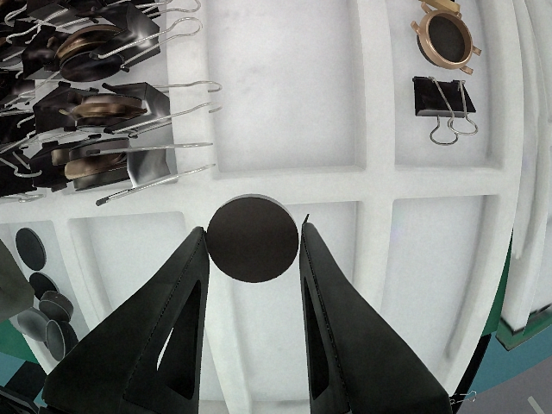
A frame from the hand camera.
So how far away from us is pixel 386,26 in this picture? About 13.2 cm.
Tell me the distance from the viewpoint to the disc near 57,329. About 17.7 cm.
Let me know the depth of pixel 461,232. About 19.0 cm.
What's the camera's distance to pixel 450,144? About 16.6 cm.
What is the distance between the camera and pixel 198,202? About 16.0 cm.
